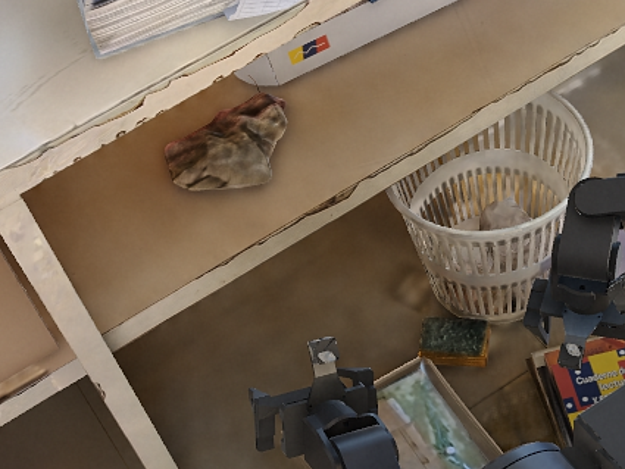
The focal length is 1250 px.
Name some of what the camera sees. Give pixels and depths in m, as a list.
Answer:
- crumpled rag (249,138): 1.627 m
- white plastic wastebasket (438,269): 1.783 m
- book (566,443): 1.686 m

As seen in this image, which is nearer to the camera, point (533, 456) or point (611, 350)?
point (533, 456)

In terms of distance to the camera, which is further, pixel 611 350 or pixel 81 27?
pixel 611 350

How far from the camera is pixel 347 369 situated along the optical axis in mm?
1436

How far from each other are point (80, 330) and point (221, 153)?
33.3 centimetres

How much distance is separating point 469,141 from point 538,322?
1.390ft

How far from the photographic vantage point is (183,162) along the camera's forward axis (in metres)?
1.643

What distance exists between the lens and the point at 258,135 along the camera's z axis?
1.639 m

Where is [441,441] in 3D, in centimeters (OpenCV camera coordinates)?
(18.0, 28.8, 173.1)

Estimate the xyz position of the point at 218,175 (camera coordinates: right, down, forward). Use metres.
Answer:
(-0.119, -0.074, 1.594)

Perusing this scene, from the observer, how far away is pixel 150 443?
5.207ft

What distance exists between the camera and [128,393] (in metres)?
1.498

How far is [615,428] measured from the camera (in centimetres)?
94.4

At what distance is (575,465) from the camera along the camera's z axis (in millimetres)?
961

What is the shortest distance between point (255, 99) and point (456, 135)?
0.903 ft

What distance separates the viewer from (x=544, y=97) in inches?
69.79

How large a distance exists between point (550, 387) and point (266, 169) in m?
0.510

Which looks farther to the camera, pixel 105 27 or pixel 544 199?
pixel 544 199
